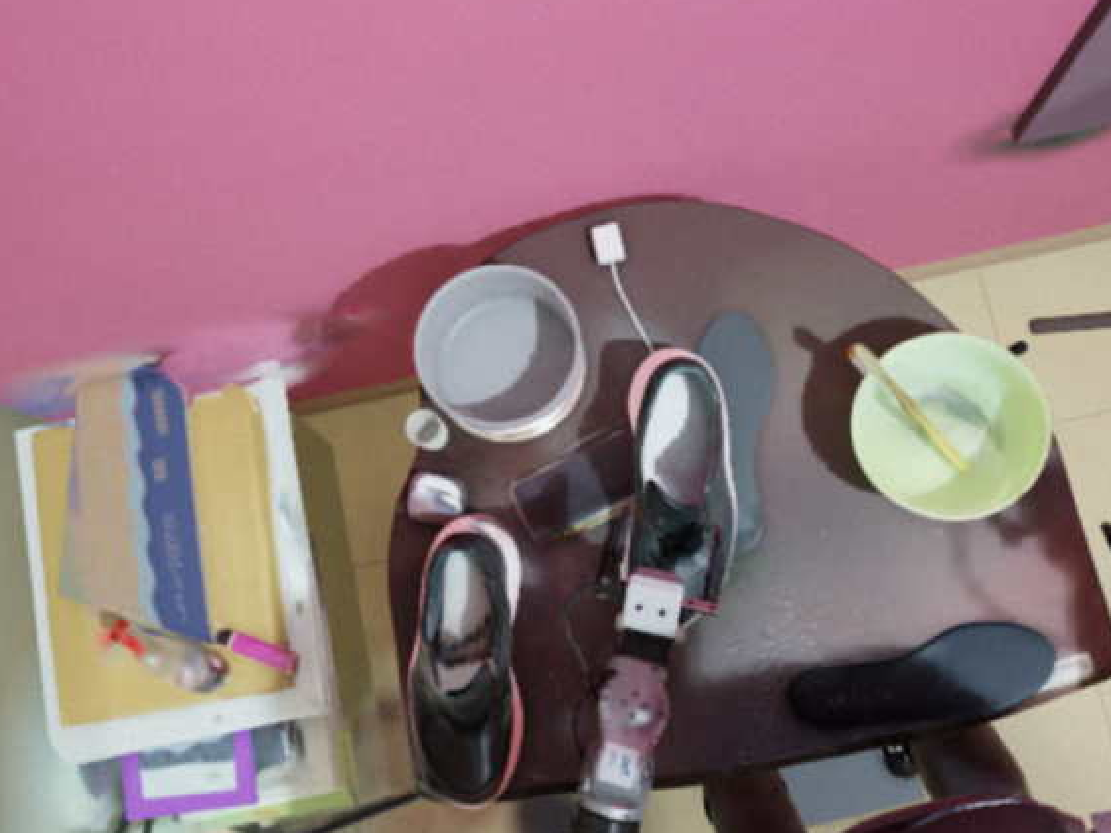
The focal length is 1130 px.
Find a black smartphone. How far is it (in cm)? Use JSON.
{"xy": [598, 490], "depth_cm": 121.3}
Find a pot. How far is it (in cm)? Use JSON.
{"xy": [470, 338], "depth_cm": 127.0}
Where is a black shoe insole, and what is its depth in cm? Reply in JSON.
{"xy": [1009, 666], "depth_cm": 113.0}
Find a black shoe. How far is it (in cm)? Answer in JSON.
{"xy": [476, 577], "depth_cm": 118.1}
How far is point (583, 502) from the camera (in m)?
1.213
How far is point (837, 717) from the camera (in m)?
1.143
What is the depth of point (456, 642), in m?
1.182
